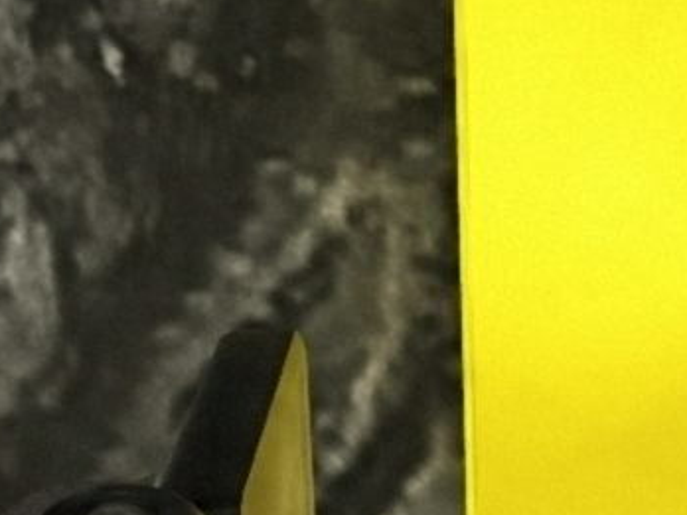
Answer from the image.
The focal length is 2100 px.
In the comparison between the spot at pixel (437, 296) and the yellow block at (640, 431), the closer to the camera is the yellow block at (640, 431).
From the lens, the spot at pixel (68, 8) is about 0.249 m away.
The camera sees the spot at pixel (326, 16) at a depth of 0.246 m.
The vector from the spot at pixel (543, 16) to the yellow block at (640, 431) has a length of 0.041 m.
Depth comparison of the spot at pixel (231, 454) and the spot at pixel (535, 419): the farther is the spot at pixel (535, 419).
